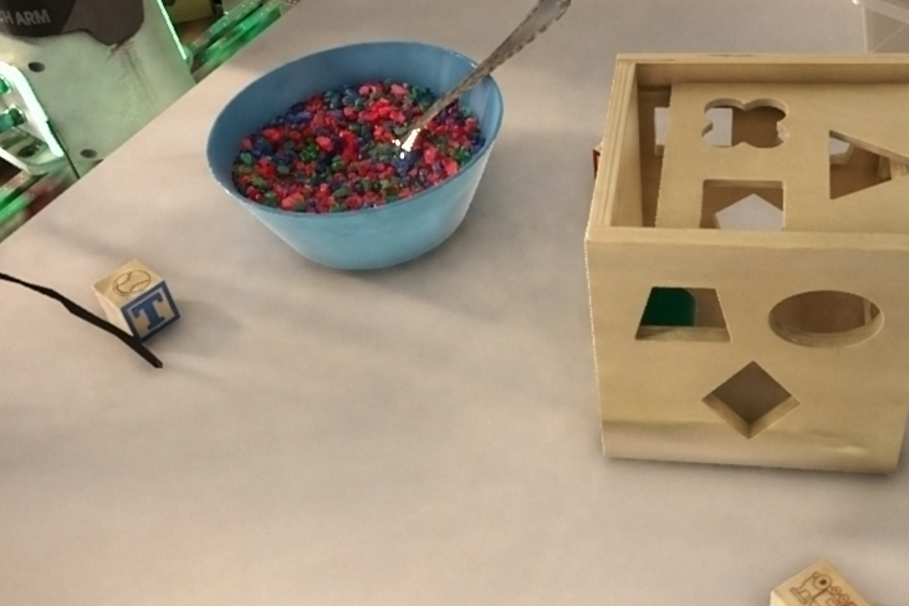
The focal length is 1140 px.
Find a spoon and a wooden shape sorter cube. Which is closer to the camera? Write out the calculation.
Spoon: at (522, 35), depth ≈ 69.1 cm
Wooden shape sorter cube: at (806, 357), depth ≈ 49.2 cm
Comparison: 49.2 < 69.1
Closer to the camera: wooden shape sorter cube
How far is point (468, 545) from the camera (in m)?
0.535
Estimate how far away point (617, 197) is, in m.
0.489
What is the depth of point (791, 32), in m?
0.818
